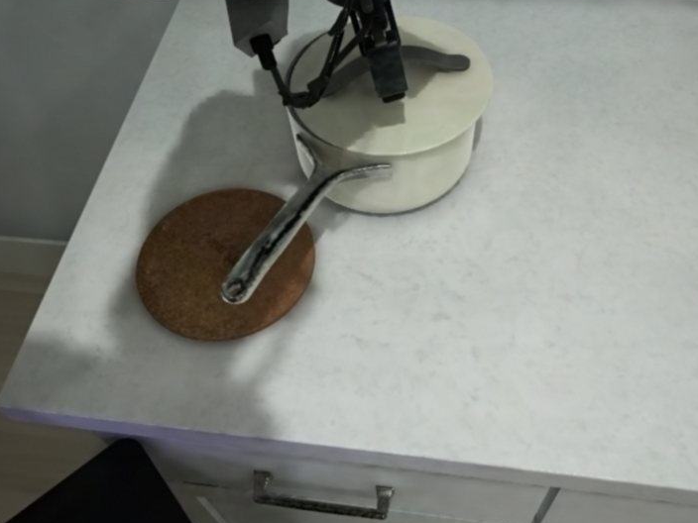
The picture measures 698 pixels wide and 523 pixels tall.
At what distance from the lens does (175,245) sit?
739mm

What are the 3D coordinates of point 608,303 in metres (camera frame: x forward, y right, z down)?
(0.674, 0.248, 0.040)

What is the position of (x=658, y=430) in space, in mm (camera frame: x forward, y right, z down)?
(604, 264, 144)

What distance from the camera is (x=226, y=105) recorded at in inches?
33.96

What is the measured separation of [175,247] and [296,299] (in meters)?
0.14

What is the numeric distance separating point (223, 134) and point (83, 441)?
1.08m

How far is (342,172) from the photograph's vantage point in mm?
656

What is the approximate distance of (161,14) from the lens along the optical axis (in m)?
1.11

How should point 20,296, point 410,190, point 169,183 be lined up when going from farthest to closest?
1. point 20,296
2. point 169,183
3. point 410,190

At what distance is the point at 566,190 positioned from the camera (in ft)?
2.47

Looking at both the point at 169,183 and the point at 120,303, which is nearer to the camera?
the point at 120,303

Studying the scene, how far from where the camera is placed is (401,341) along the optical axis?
66.9 centimetres

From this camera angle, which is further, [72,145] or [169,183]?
[72,145]

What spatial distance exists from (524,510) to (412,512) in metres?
0.14

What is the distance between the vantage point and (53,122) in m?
1.38

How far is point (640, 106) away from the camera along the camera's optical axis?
812mm

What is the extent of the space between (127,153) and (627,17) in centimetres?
64.9
